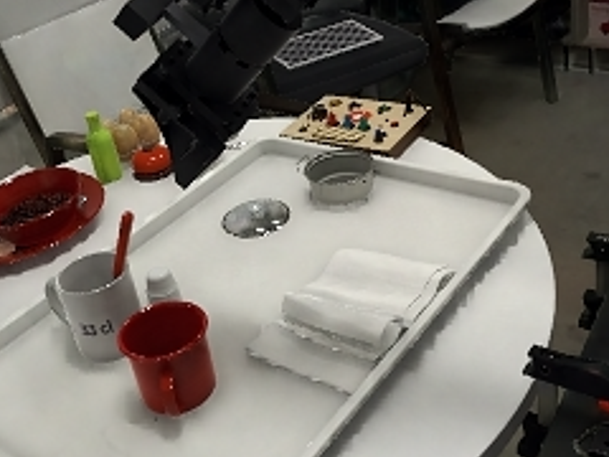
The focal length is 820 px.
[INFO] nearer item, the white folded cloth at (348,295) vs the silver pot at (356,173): white folded cloth
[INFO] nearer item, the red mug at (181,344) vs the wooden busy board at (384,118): red mug
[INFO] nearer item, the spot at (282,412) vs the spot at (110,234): spot at (282,412)
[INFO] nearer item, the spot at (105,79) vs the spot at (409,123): spot at (409,123)
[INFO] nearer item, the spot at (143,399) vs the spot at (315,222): spot at (143,399)
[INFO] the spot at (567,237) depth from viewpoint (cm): 223.4
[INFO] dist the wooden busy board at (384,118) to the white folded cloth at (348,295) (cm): 44.5
